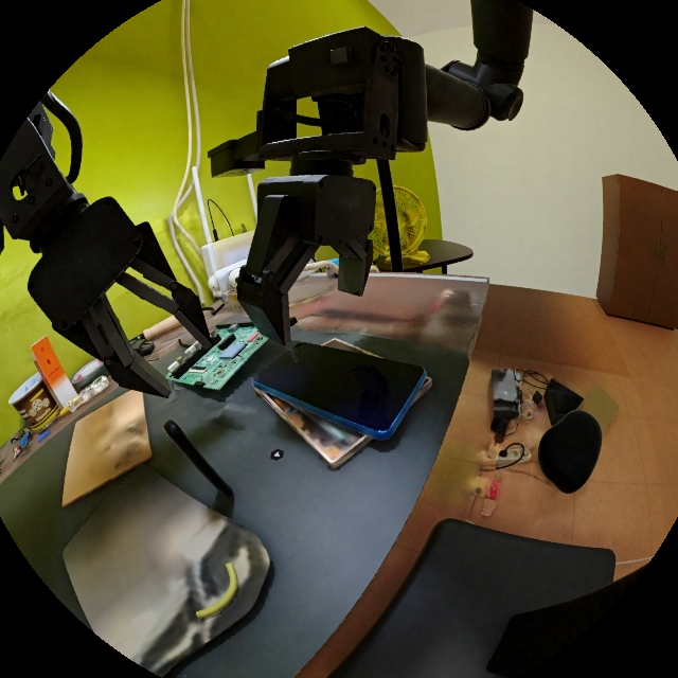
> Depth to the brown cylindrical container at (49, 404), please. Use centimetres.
23.9
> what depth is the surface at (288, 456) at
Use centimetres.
17.2
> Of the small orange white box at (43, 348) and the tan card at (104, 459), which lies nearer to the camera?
tan card
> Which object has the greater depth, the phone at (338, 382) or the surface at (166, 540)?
phone at (338, 382)
